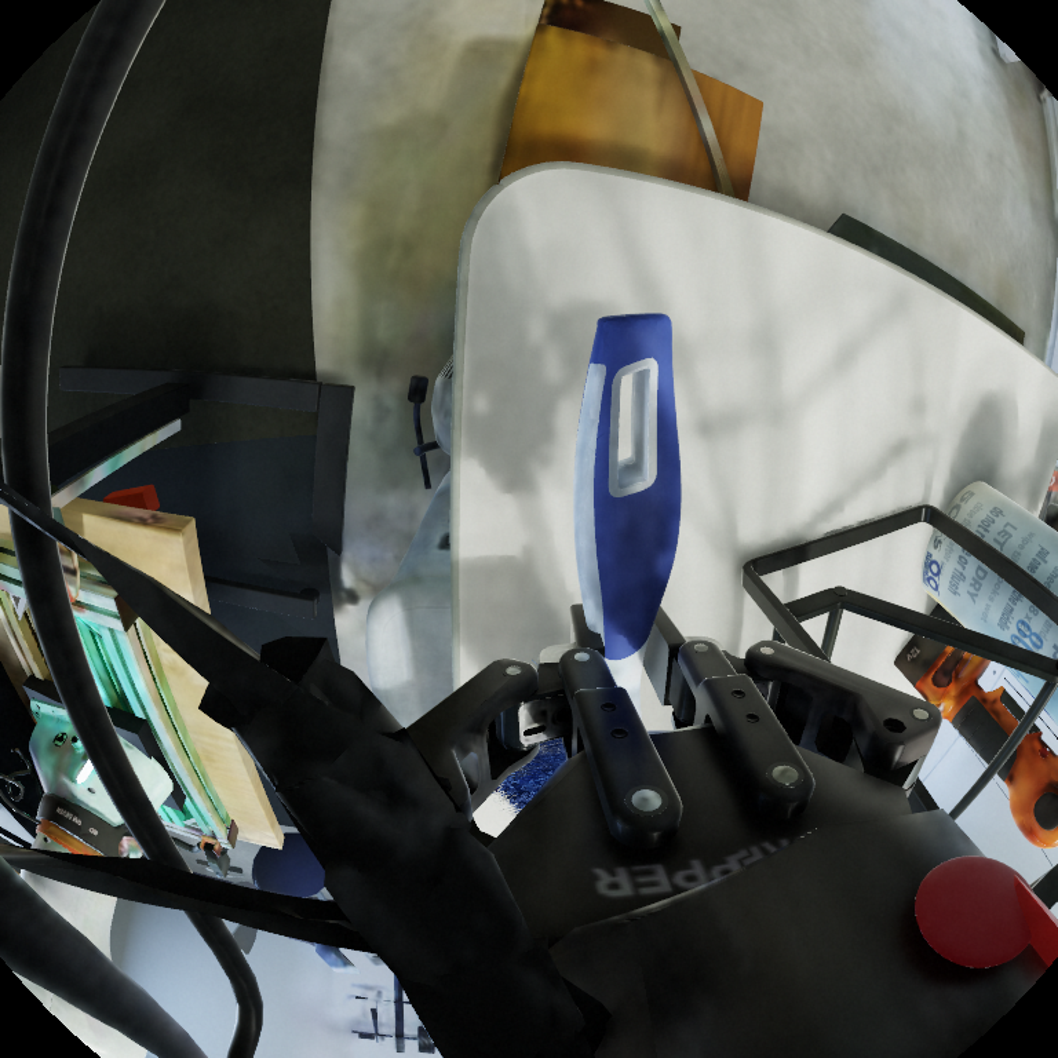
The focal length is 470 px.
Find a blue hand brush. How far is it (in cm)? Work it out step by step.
Position in the image: (612, 548)
Edge pixels: (573, 515), (680, 515)
Size in the image = 680 - 573 = 107 px
True size ≈ 2.8 cm
Distance = focal length * true size / size in the image = 470 * 2.8 / 107 = 12.3 cm
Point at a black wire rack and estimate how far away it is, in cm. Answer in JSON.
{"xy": [995, 561], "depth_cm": 19.4}
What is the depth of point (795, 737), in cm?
10.8
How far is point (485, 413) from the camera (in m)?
0.207
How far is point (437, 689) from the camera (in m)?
0.634
